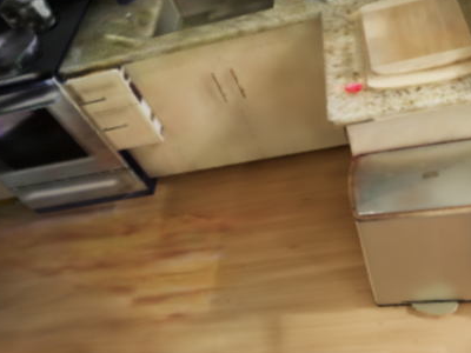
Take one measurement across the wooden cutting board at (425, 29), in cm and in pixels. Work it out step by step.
Real size ≈ 29.4 cm
Edge pixels: (366, 43), (464, 21)
Size in the image = sqrt((464 - 366)^2 + (43 - 21)^2) = 100 px
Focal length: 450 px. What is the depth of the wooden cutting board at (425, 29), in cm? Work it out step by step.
Depth = focal length * real size / size in the image = 450 * 29.4 / 100 = 132.3 cm
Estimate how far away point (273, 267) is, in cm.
208.6
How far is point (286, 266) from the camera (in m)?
2.07
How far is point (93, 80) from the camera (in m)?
1.87
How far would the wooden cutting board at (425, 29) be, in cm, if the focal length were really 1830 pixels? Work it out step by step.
Depth = focal length * real size / size in the image = 1830 * 29.4 / 100 = 538.0 cm
